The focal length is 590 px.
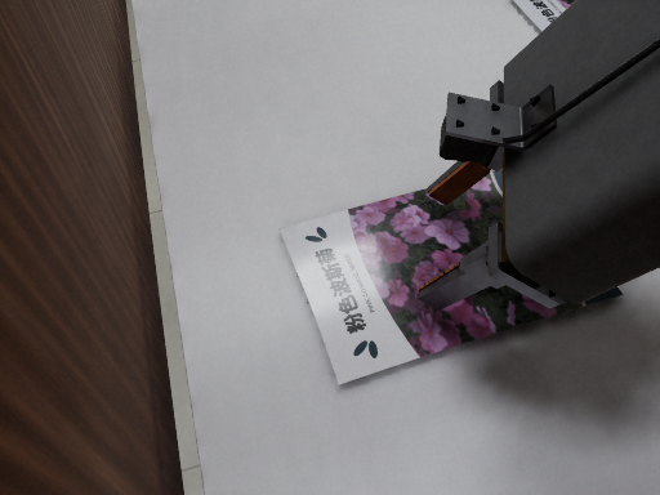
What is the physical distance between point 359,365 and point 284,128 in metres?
0.197

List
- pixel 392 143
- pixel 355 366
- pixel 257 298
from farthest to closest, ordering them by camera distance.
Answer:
1. pixel 392 143
2. pixel 257 298
3. pixel 355 366

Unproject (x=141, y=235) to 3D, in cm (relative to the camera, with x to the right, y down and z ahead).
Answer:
(-12.7, -0.8, 39.9)

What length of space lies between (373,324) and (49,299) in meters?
0.177

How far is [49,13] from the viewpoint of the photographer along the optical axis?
0.295 metres

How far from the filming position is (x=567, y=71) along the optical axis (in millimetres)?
258

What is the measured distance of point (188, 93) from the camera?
0.457 meters

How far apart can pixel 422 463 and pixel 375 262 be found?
0.385 ft

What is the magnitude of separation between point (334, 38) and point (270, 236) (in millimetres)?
216

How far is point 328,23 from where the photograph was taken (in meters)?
0.511

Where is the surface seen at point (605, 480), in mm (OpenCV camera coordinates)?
(129, 109, 279)

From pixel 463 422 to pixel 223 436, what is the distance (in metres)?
0.120

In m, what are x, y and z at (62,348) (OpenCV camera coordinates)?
(-0.088, 0.033, 0.196)

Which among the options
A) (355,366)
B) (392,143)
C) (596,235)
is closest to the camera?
(596,235)

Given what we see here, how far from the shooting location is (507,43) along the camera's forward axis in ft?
1.606

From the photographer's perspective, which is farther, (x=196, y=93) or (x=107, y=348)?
(x=196, y=93)

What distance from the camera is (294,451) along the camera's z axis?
0.948 ft

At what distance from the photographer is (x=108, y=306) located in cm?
26.9

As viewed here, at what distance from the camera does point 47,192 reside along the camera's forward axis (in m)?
0.221

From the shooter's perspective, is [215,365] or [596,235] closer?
[596,235]

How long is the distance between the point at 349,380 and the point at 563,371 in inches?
4.45

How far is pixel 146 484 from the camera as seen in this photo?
25.7 centimetres

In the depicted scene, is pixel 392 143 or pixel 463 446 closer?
pixel 463 446
